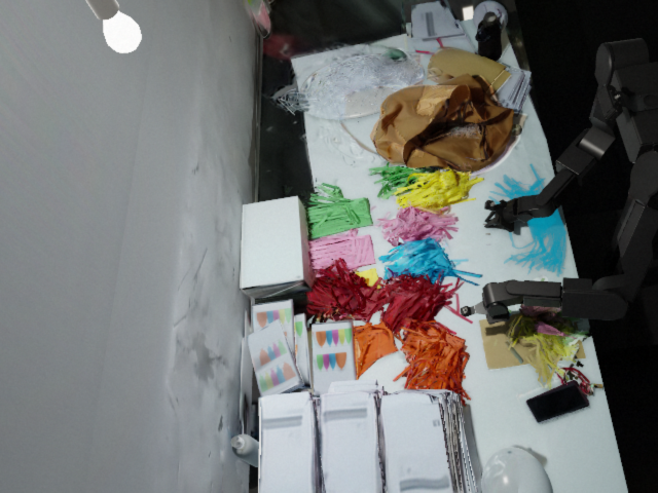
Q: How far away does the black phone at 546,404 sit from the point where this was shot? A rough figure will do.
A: 2.0 m.
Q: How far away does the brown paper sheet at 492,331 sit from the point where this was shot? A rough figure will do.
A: 2.2 m.
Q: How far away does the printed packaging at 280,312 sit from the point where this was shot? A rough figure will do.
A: 2.3 m.
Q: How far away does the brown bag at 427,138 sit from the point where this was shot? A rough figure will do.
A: 2.5 m.
